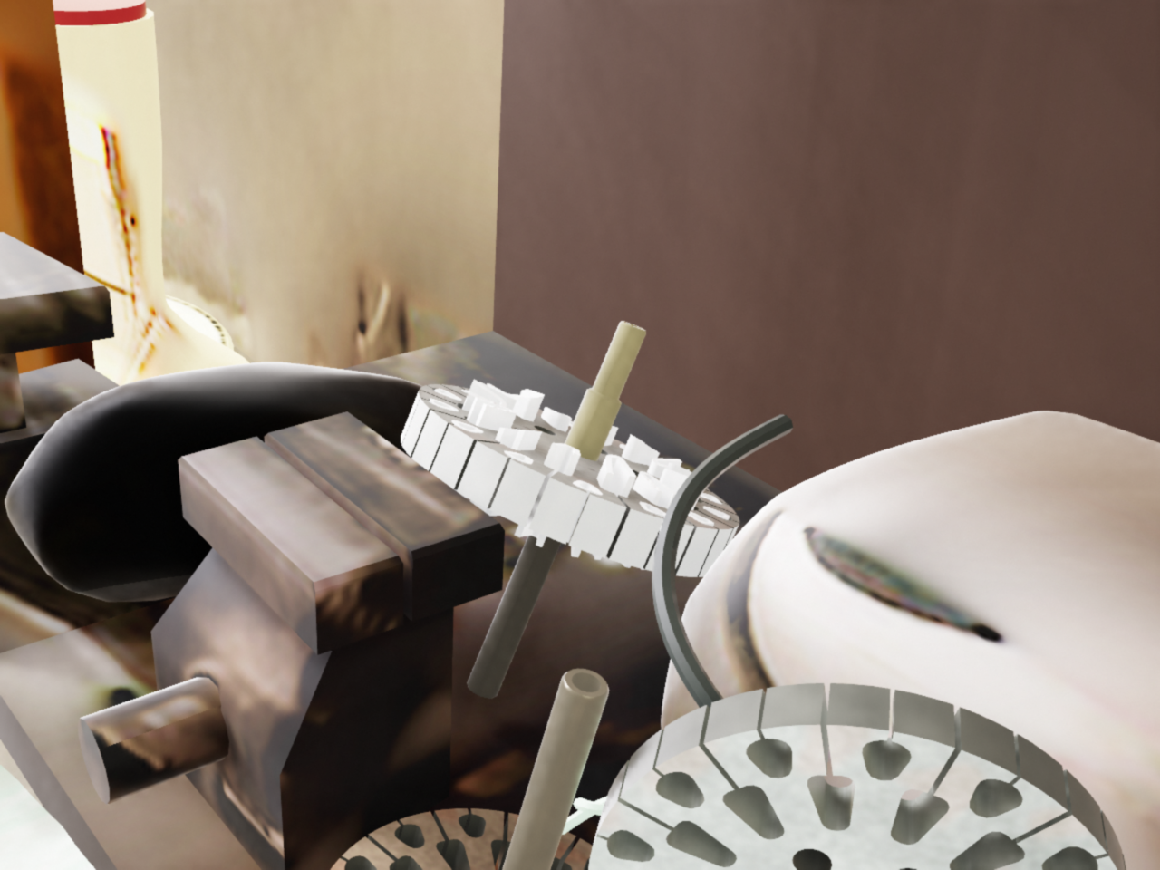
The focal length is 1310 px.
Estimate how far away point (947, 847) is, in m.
0.302
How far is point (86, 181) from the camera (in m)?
0.787
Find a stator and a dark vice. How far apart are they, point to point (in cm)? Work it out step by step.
Stator: pixel (588, 491), depth ≈ 41.6 cm
Dark vice: pixel (334, 661), depth ≈ 39.3 cm
Offset in the image plane ≈ 9.1 cm
Depth offset = 41.6 - 39.3 = 2.3 cm
Total distance = √(offset in the image plane² + depth offset²) = √(9.1² + 2.3²) = 9.4 cm
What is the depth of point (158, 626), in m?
0.447
